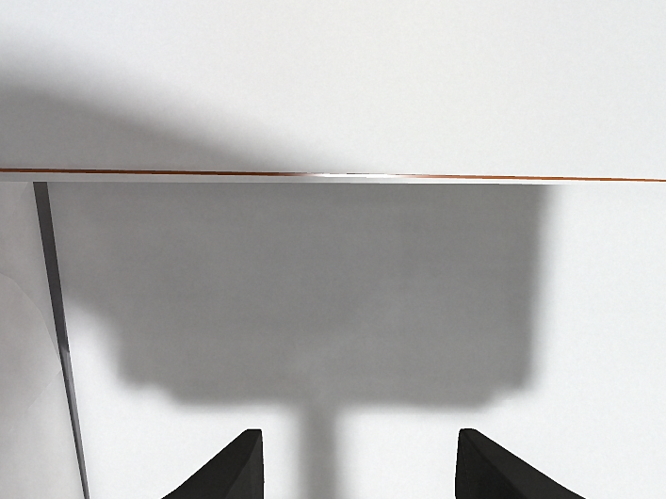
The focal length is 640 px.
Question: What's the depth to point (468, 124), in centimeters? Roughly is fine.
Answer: About 8 cm

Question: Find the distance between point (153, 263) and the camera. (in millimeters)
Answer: About 159 mm

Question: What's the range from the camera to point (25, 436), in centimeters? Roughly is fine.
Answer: About 15 cm

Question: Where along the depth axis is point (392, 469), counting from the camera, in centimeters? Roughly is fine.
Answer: About 17 cm

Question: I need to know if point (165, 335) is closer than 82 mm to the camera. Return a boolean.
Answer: False

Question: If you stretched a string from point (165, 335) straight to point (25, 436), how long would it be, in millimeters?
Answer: About 38 mm

